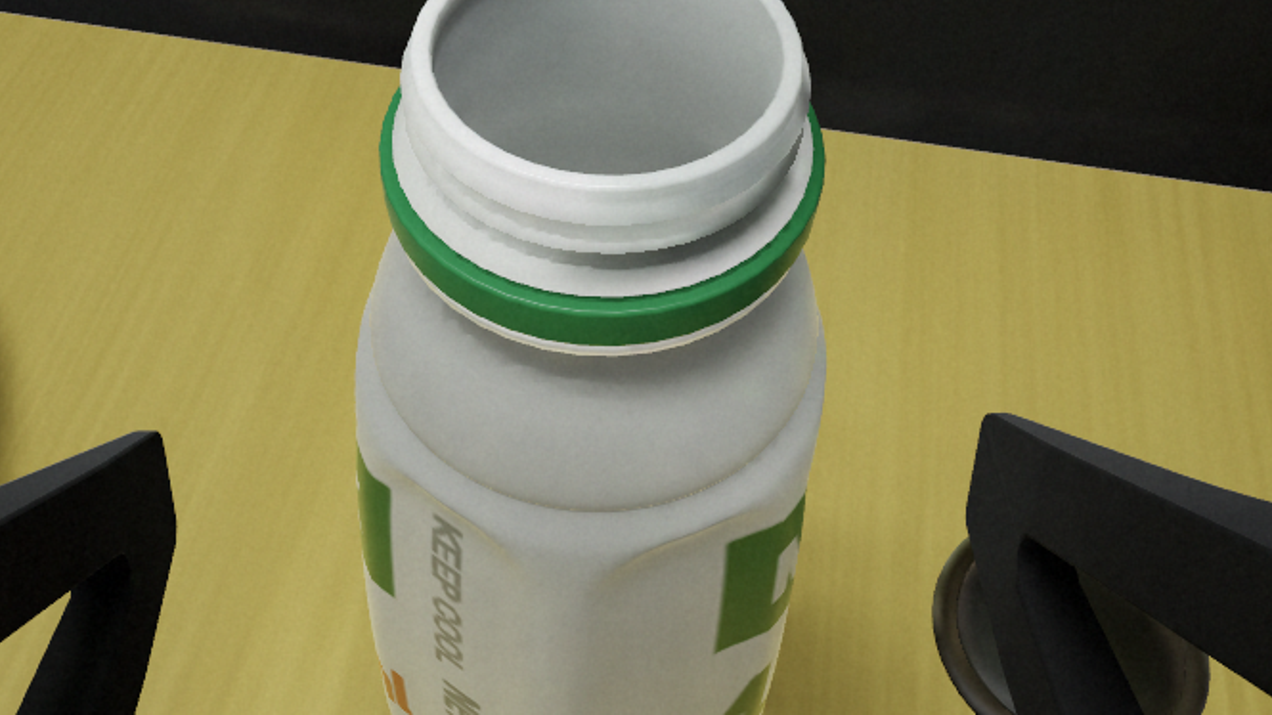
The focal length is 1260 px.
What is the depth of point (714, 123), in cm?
12.8
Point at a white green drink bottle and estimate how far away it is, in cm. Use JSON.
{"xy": [515, 528], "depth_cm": 12.5}
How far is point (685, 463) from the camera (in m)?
0.120
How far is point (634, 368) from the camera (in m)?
0.115
